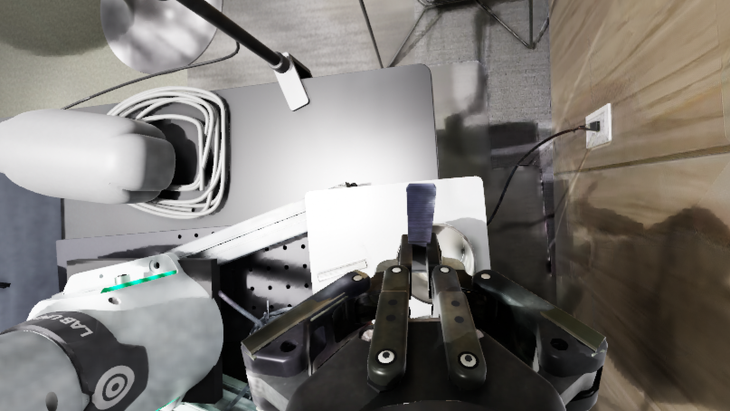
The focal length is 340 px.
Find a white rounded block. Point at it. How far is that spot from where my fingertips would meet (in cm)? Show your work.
Where the fingertips would meet: at (419, 252), depth ≈ 20.9 cm
White rounded block: at (82, 145), depth ≈ 38.8 cm
Ahead = object depth - fingertip depth = 38.8 - 20.9 = 17.9 cm
Right of the fingertips ≈ -37.8 cm
Down from the fingertips ≈ -8.7 cm
Straight-line distance = √(ahead² + right² + down²) = √(17.9² + (-37.8)² + (-8.7)²) = 42.7 cm
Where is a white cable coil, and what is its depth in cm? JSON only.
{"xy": [146, 100], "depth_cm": 48.3}
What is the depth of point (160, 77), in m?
1.506
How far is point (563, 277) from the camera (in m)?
1.168
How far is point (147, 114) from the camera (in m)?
0.489
